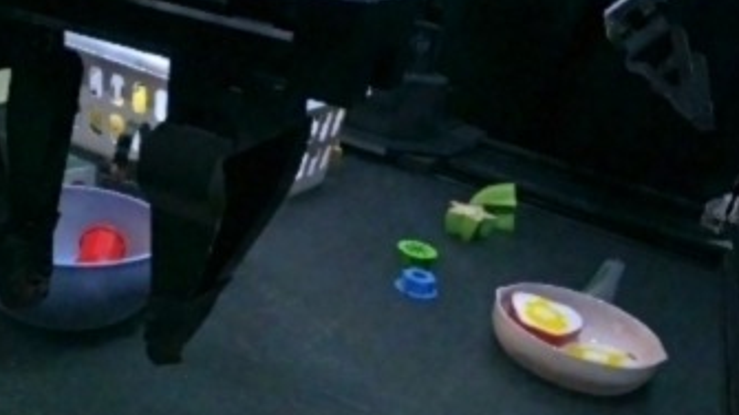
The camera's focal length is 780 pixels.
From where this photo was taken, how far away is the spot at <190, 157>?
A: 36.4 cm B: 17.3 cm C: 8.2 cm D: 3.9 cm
B: 17.3 cm
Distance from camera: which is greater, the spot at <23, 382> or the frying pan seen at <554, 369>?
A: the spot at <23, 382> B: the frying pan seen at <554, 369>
B: the frying pan seen at <554, 369>
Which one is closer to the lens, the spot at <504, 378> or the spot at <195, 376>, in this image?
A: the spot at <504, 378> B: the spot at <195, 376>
B: the spot at <195, 376>
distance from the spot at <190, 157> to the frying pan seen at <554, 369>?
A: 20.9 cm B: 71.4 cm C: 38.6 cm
C: 38.6 cm
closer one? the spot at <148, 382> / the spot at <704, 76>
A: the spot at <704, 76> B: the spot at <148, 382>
B: the spot at <148, 382>
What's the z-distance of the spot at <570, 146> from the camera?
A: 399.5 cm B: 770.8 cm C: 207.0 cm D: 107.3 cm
D: 107.3 cm
